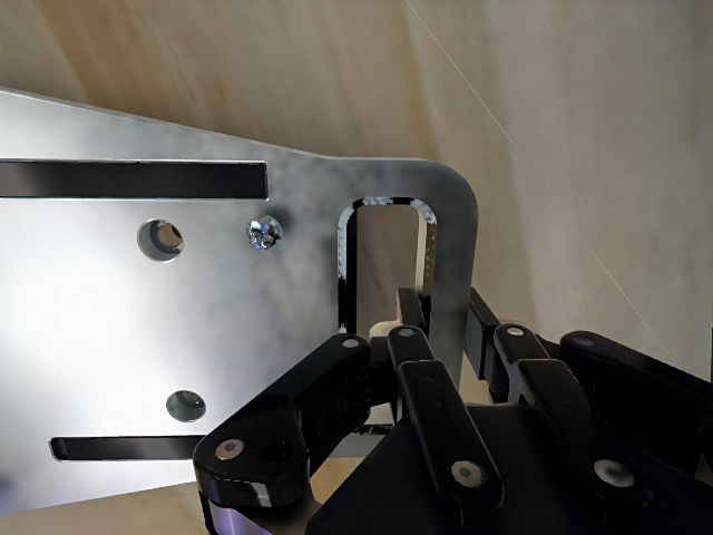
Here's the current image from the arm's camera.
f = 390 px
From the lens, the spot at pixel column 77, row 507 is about 9 inches away.
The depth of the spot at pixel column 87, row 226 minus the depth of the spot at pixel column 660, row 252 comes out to -4 inches.
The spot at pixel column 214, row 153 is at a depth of 5 inches.
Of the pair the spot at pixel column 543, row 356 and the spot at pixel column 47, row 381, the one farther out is the spot at pixel column 47, row 381.
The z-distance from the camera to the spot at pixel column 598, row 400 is 5 inches.
